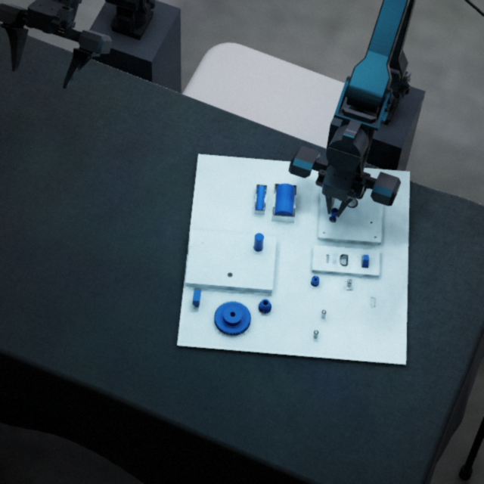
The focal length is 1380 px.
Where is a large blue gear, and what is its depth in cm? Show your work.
Position in the image: (229, 313)
Opposite edges: (214, 318), (250, 318)
Size in pixels = 250 - 214 = 36 px
True size ~ 6.2 cm
Distance = focal length * true size / size in pixels = 1380 * 6.2 / 36 = 237.7 cm
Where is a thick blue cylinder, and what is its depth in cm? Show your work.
Position in the image: (281, 207)
Opposite edges: (283, 215), (286, 183)
Size in pixels = sqrt((286 - 283)**2 + (215 - 183)**2) = 32 px
True size ~ 5.9 cm
Distance = focal length * true size / size in pixels = 1380 * 5.9 / 32 = 254.4 cm
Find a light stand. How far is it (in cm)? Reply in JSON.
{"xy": [467, 471], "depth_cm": 298.1}
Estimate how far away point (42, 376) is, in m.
2.313
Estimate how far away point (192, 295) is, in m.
2.362
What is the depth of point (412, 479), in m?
2.216
